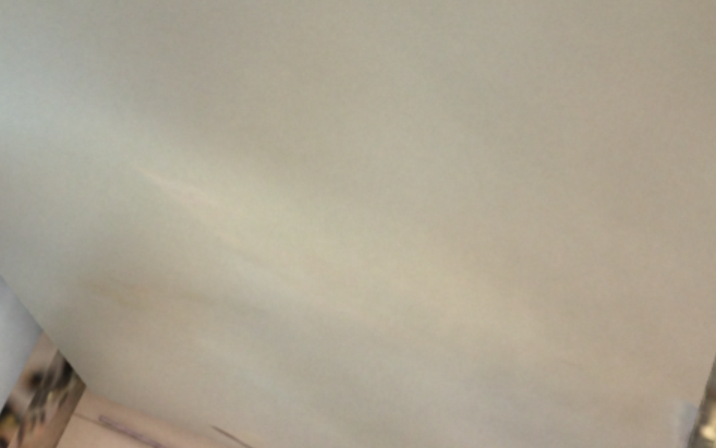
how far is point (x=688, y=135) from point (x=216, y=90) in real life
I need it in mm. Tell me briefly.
I'd say 234mm.
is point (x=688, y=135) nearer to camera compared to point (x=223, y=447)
Yes.
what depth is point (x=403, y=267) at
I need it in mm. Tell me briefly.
It's 839mm away.
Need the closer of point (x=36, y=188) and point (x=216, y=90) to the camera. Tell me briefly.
Point (x=216, y=90) is nearer.
